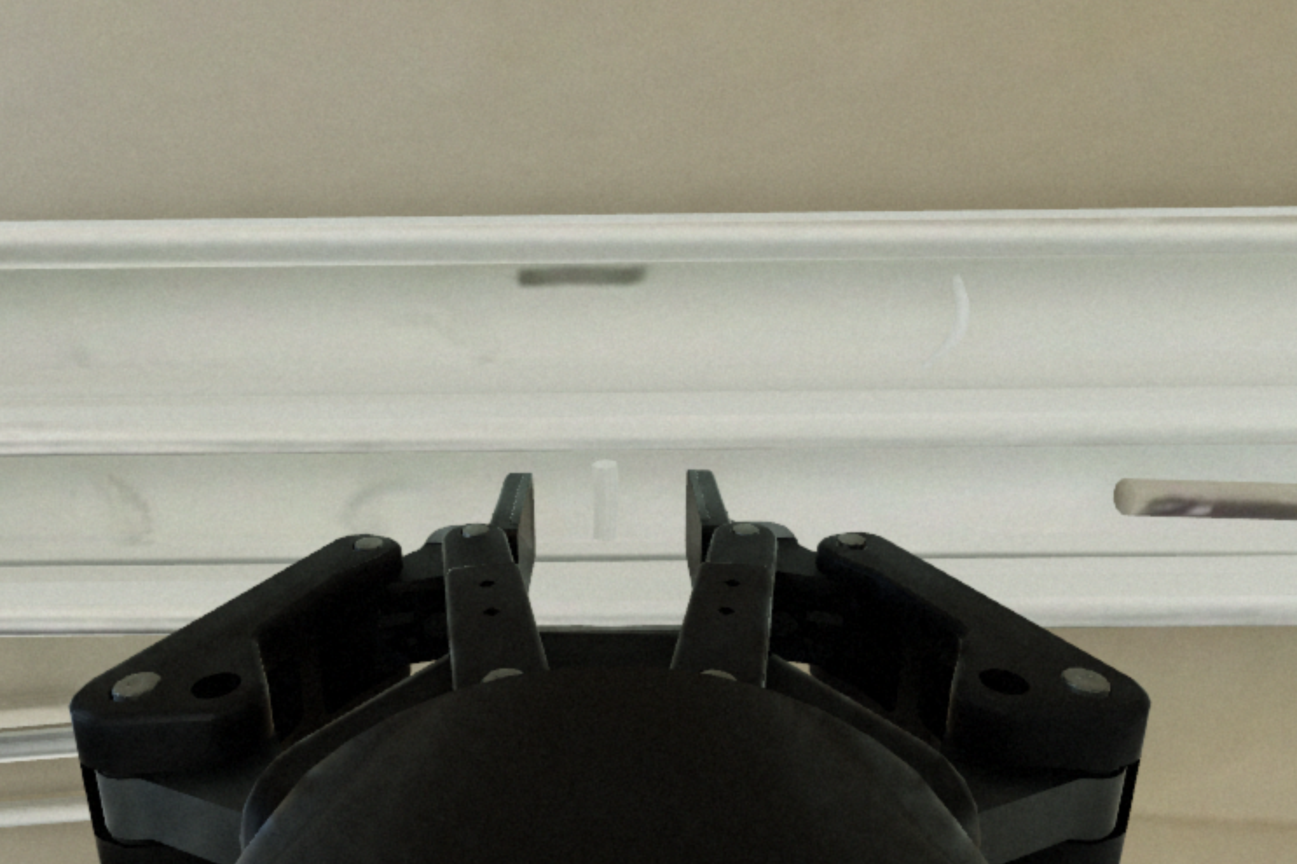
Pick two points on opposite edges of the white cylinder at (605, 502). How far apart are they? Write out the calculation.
Real size ~ 2.1 cm
Edge pixels: (604, 459), (606, 541)
Apparent size = sqrt((606 - 604)**2 + (541 - 459)**2) = 82 px
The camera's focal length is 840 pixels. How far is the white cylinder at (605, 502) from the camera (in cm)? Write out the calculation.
Depth = focal length * real size / apparent size = 840 * 2.1 / 82 = 21.5 cm
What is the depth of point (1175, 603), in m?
0.195
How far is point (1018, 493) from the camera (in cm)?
21.1
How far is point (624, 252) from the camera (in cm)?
17.3
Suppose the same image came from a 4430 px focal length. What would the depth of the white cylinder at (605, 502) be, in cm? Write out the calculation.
Depth = focal length * real size / apparent size = 4430 * 2.1 / 82 = 113.5 cm
